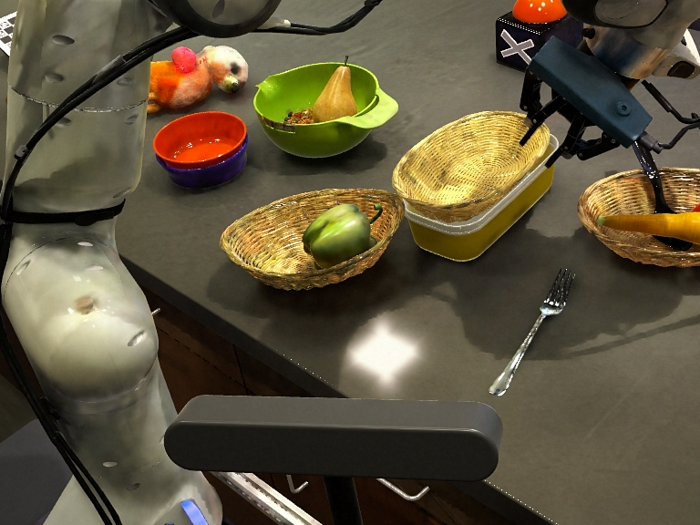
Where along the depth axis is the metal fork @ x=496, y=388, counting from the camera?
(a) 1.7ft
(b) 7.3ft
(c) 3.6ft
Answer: (c) 3.6ft
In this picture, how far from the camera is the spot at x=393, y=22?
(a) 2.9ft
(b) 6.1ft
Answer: (b) 6.1ft
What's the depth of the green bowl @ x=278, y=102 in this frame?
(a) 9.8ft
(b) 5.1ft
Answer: (b) 5.1ft
